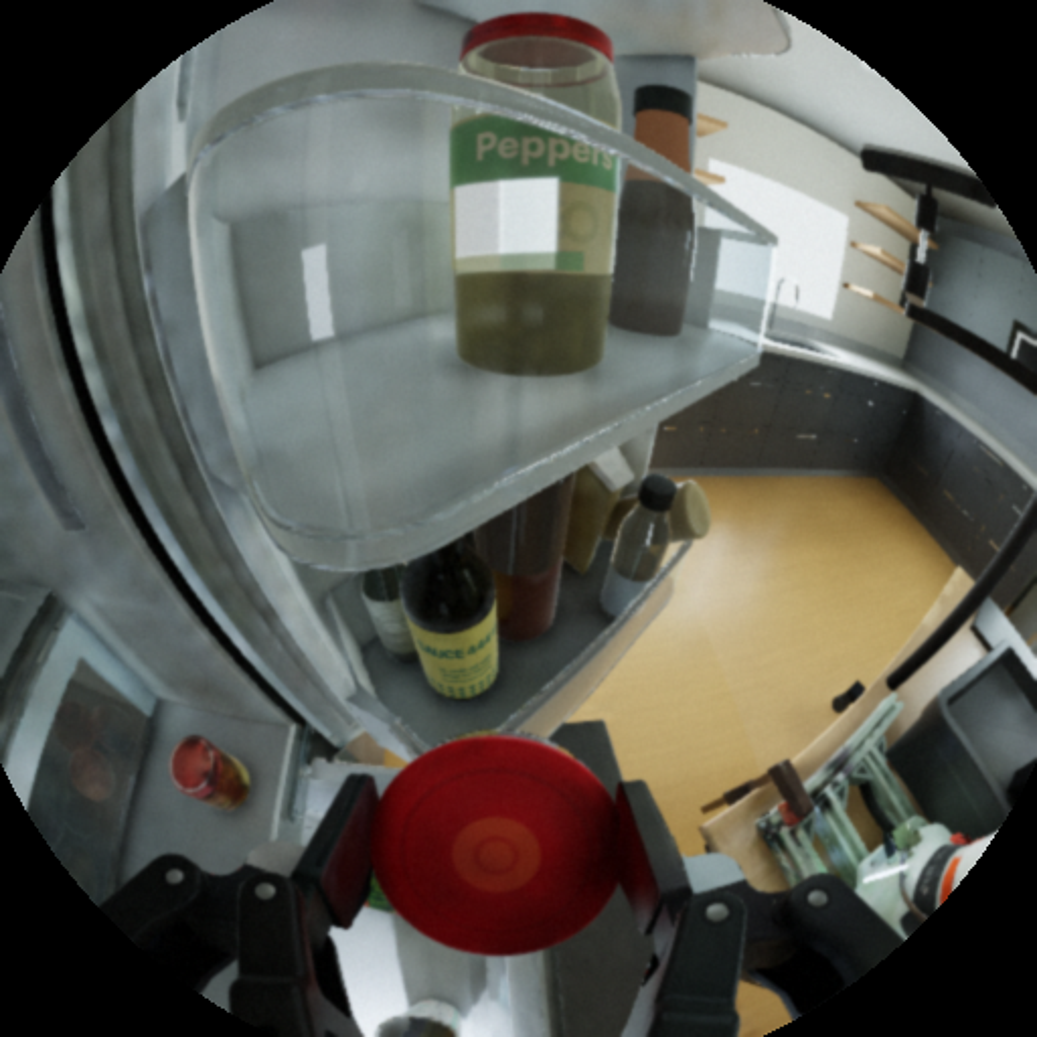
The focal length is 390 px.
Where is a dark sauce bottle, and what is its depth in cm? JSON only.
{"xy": [438, 598], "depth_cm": 22.9}
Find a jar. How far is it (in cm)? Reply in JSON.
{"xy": [217, 768], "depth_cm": 22.2}
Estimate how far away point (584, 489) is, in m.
0.375
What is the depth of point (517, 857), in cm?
6.9
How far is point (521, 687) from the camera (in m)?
0.330
